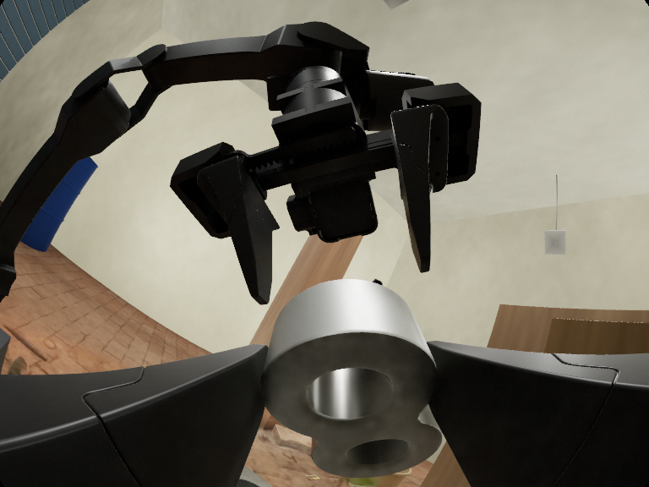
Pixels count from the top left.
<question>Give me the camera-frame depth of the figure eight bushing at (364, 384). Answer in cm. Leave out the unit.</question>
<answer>7.0</answer>
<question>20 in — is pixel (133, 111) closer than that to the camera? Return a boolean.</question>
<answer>true</answer>
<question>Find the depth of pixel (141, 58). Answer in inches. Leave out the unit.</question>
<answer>8.4</answer>
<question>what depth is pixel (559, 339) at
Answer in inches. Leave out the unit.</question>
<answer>16.8</answer>
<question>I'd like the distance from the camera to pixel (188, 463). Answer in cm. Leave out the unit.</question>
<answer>2.5</answer>
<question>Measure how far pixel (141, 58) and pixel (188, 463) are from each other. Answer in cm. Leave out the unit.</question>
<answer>35.4</answer>
